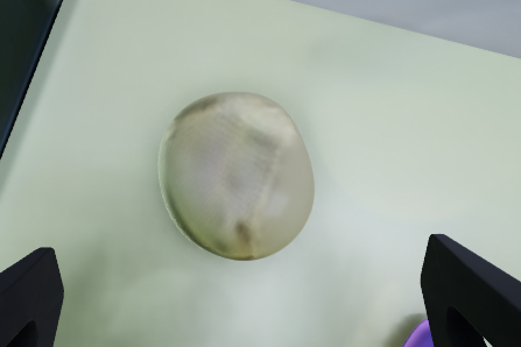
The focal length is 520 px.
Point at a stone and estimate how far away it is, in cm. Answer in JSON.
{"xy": [220, 175], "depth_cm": 15.7}
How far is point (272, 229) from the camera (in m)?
0.15
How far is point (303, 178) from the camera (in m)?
0.16
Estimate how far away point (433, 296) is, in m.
0.11
